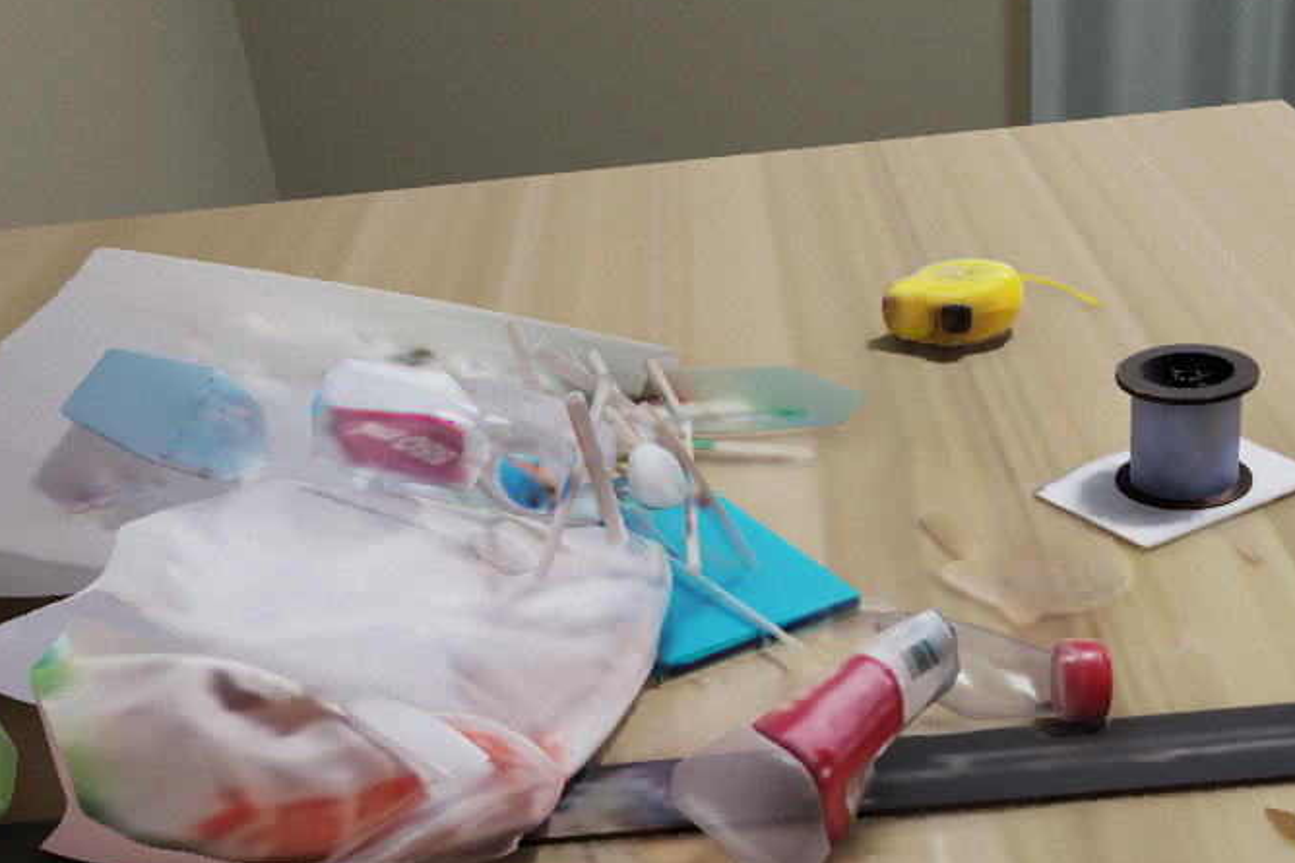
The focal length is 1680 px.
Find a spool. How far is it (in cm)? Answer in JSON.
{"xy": [1185, 476], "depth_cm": 83.1}
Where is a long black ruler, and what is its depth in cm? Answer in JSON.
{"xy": [987, 782], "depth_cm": 65.9}
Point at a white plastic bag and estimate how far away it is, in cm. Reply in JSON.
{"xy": [196, 578], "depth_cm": 64.0}
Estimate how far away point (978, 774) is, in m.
0.664
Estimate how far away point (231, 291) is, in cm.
104.6
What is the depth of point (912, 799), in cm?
65.4
